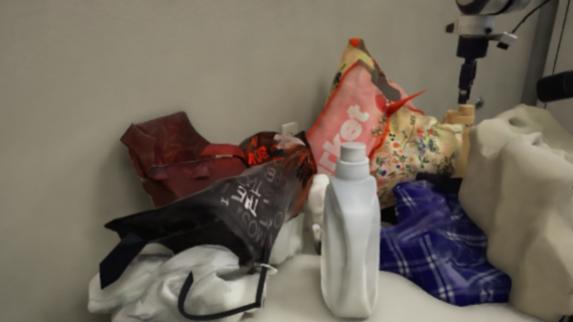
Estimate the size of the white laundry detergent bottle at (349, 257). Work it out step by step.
Physical span ~ 27.1 cm
Edges: (348, 316), (352, 163)
Span in the image = sqrt((352 - 348)**2 + (316 - 163)**2) = 153 px
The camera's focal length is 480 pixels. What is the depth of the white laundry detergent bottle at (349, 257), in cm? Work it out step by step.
Depth = focal length * physical span / span in the image = 480 * 27.1 / 153 = 85.0 cm
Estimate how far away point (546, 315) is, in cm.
84.7
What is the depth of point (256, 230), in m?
0.828
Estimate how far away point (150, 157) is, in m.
0.894
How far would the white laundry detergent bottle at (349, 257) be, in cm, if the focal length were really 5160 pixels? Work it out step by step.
Depth = focal length * physical span / span in the image = 5160 * 27.1 / 153 = 914.0 cm
